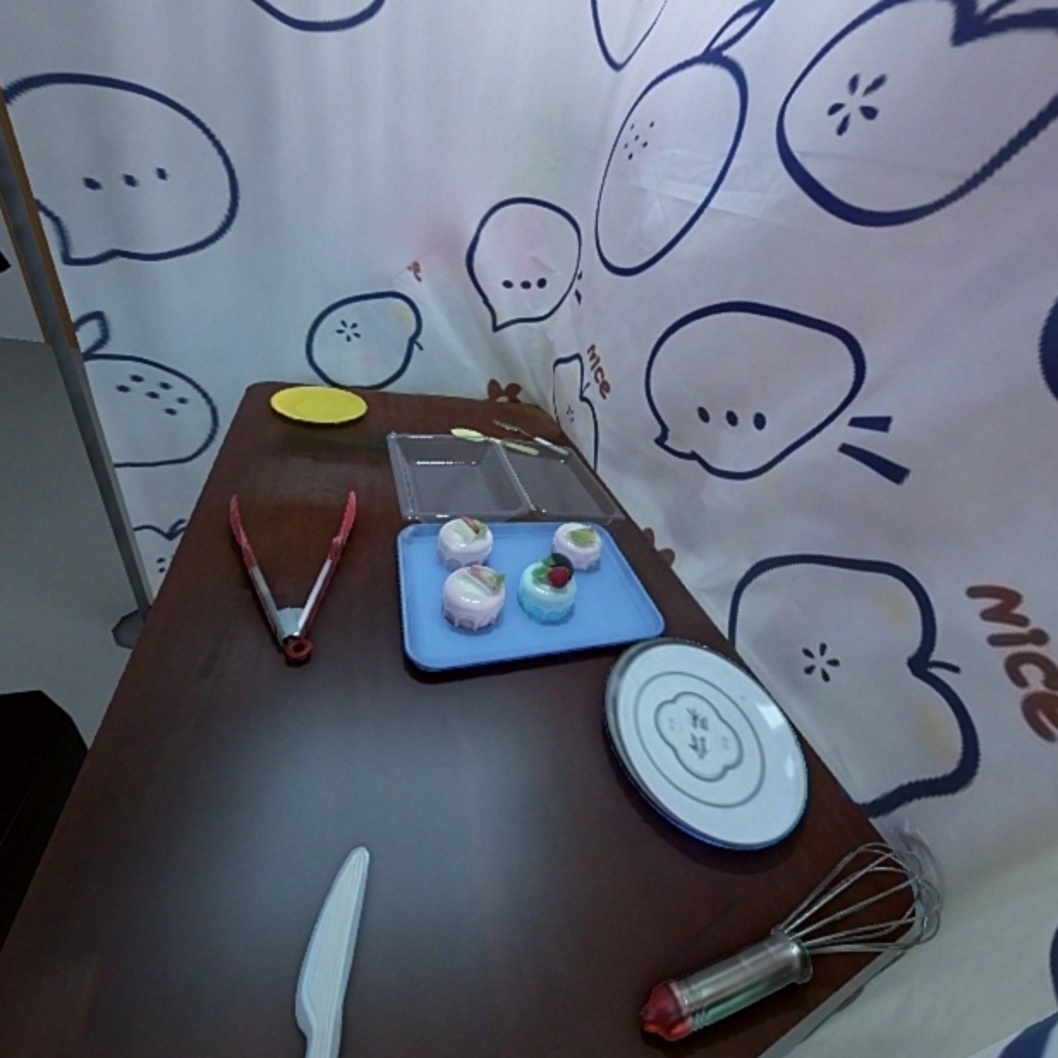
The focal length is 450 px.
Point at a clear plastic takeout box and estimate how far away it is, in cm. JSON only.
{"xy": [560, 480], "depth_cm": 80.3}
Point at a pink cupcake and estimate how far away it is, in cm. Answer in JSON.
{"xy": [474, 608], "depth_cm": 46.7}
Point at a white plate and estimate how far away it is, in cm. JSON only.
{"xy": [708, 717], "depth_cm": 46.4}
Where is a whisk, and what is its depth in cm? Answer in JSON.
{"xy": [761, 978], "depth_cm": 28.7}
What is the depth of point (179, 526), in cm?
97.4
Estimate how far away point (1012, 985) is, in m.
0.218
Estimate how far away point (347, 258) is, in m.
0.774
